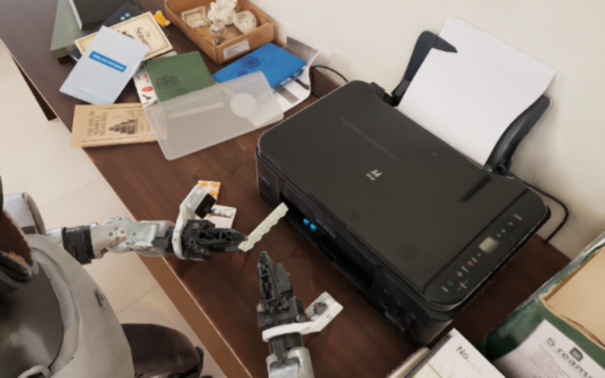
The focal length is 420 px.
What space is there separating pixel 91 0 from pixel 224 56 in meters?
0.412

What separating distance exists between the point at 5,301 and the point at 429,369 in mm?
518

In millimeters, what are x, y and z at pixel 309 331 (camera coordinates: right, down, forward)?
(11, 205, 603)

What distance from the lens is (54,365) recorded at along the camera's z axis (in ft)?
1.156

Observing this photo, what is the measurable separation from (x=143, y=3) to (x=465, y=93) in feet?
3.392

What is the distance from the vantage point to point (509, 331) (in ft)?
1.902

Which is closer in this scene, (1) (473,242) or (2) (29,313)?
(2) (29,313)

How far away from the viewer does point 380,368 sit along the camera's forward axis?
0.682 meters

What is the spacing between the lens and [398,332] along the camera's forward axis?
71.9cm

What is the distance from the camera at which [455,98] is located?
0.792m

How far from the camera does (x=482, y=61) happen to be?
0.751 meters

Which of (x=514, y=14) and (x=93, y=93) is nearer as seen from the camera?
(x=514, y=14)

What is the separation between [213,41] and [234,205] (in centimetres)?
57.6

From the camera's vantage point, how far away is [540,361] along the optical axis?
0.561m

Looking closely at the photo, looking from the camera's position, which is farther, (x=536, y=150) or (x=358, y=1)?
(x=358, y=1)

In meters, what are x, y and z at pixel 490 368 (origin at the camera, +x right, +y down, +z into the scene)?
(0.267, 0.255, 0.595)

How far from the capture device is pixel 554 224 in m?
0.819

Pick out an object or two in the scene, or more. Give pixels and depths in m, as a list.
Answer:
- brown book (131, 120): 0.982 m
- light blue book (99, 81): 1.019 m
- black printer (358, 195): 0.689 m
- white paper sheet (465, 115): 0.783 m
- cream book (135, 30): 1.088 m
- translucent plastic sheet (251, 105): 1.009 m
